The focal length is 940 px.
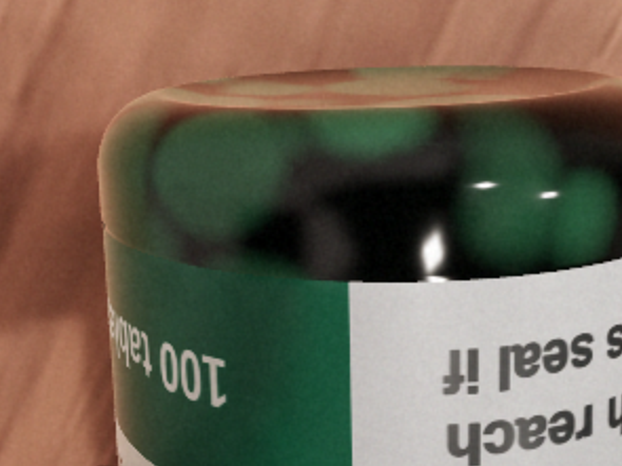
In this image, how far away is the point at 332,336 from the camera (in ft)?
0.211

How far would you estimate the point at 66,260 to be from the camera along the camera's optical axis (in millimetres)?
142

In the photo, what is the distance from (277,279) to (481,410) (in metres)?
0.016

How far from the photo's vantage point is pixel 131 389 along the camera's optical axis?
0.077 meters

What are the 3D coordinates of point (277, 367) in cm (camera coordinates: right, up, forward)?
(-0.2, -0.9, 6.6)

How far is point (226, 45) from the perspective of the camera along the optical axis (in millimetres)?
137

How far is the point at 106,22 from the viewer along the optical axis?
0.134 meters

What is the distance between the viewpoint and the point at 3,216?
0.139m

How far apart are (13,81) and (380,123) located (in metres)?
0.087

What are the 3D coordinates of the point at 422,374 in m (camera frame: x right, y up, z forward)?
(0.007, -0.009, 0.065)

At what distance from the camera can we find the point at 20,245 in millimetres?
141

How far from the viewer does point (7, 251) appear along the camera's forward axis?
0.462 ft

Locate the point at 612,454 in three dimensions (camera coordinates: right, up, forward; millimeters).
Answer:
(21, -15, 71)

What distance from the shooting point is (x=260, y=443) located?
0.068m
